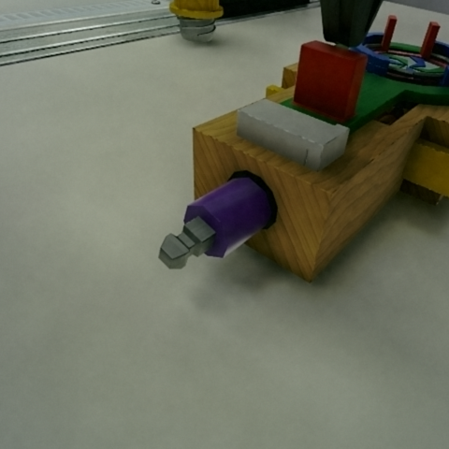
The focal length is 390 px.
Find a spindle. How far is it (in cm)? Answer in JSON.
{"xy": [235, 204], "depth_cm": 11.8}
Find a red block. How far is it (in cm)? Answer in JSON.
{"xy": [340, 84], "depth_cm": 13.2}
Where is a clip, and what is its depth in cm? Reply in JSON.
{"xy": [431, 27], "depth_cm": 20.4}
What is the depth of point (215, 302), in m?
0.126
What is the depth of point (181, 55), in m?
0.315
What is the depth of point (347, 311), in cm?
12.8
